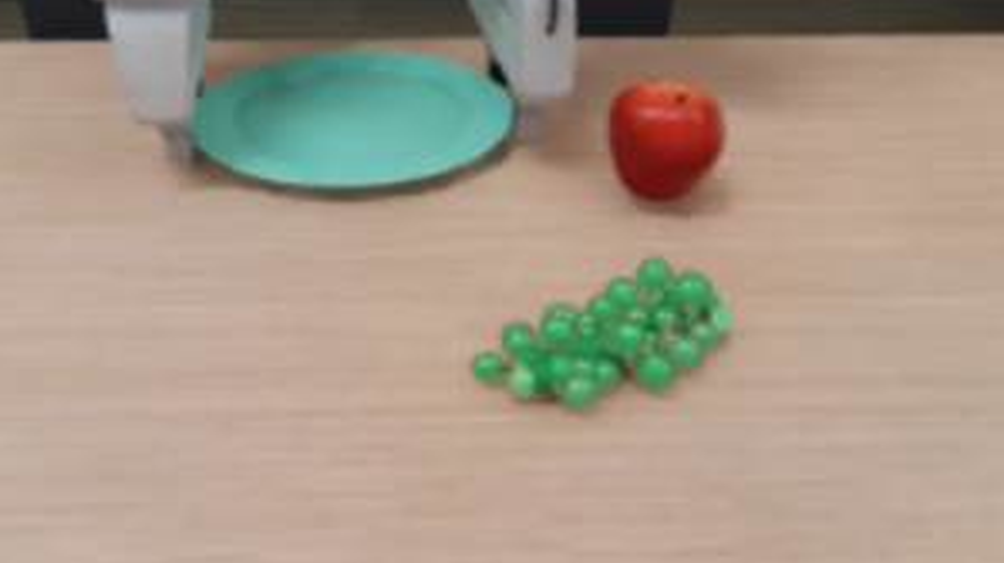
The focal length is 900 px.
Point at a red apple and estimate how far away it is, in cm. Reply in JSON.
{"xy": [668, 146], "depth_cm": 54.6}
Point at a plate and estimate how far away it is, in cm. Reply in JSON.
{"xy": [277, 109], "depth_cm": 69.8}
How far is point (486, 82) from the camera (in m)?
0.719
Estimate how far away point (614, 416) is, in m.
0.430
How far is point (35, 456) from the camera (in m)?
0.409
